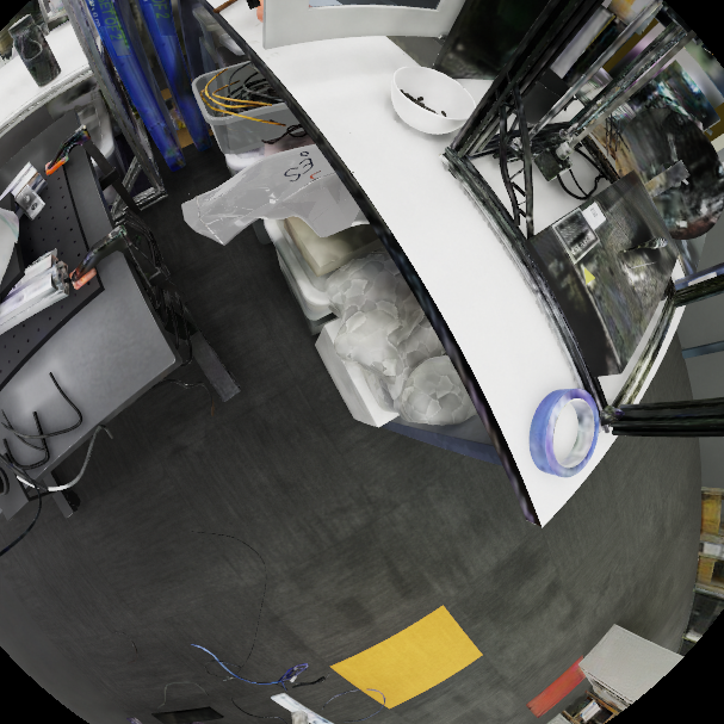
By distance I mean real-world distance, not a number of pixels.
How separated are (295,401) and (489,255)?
0.92 meters

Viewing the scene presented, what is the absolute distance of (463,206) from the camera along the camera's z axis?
0.33 meters

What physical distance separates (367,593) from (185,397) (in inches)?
42.14

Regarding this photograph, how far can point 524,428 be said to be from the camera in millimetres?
318

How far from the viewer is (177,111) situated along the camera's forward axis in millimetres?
1007

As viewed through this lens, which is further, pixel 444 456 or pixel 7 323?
pixel 444 456

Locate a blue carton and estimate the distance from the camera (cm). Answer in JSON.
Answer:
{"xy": [128, 53], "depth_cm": 42.5}

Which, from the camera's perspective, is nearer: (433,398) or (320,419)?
(433,398)

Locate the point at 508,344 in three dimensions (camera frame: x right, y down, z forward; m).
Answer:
(0.160, -0.017, 0.323)

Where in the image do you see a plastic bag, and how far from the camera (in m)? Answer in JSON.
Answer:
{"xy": [217, 217], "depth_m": 0.361}

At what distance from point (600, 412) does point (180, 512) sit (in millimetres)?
1271

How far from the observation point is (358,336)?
570 millimetres

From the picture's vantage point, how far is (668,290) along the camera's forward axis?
41.3 cm

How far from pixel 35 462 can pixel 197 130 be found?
1340 millimetres

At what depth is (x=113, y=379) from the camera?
11.55 inches

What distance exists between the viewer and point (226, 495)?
3.359 feet

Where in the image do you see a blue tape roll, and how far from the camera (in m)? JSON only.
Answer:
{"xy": [581, 459], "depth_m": 0.304}

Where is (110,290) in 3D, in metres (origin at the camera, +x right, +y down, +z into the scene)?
(-0.309, -0.083, 0.300)

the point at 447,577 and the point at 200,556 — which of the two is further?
the point at 447,577

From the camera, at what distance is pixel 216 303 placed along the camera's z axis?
1084mm
